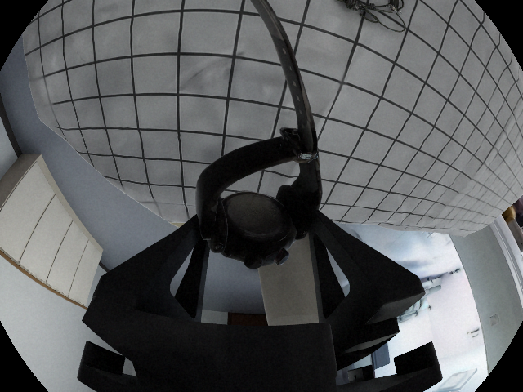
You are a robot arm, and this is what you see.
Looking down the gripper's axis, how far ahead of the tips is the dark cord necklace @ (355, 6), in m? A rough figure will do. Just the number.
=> 0.07
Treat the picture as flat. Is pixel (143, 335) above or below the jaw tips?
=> below
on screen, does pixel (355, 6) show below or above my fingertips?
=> above
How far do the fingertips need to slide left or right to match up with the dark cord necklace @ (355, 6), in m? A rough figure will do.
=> 0.07 to the right
